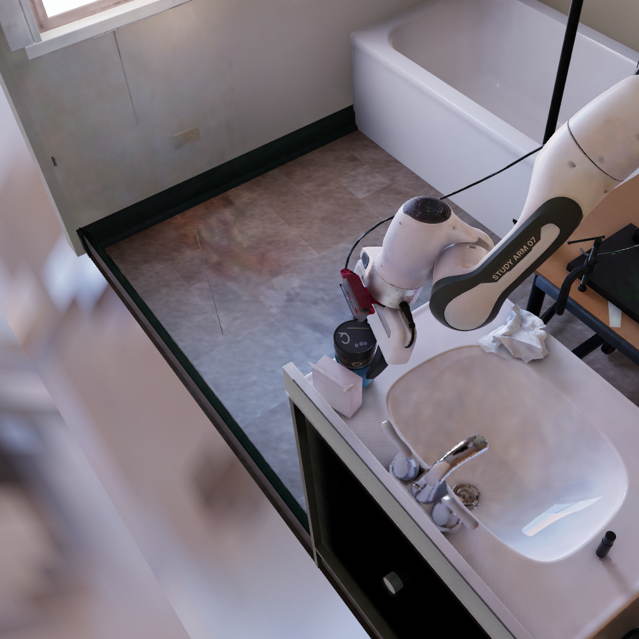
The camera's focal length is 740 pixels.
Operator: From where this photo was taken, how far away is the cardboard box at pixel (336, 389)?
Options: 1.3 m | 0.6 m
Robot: 1.3 m
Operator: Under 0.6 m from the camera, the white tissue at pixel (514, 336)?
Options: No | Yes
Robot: No
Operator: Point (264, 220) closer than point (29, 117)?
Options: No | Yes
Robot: No
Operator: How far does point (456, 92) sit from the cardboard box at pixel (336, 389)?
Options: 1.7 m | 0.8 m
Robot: 1.7 m
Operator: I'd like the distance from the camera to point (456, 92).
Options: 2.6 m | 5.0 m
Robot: 2.6 m
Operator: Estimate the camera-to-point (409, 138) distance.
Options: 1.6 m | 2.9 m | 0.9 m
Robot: 2.9 m
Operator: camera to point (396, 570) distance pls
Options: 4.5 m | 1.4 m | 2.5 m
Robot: 1.4 m
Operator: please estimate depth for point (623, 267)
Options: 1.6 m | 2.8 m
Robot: 1.6 m
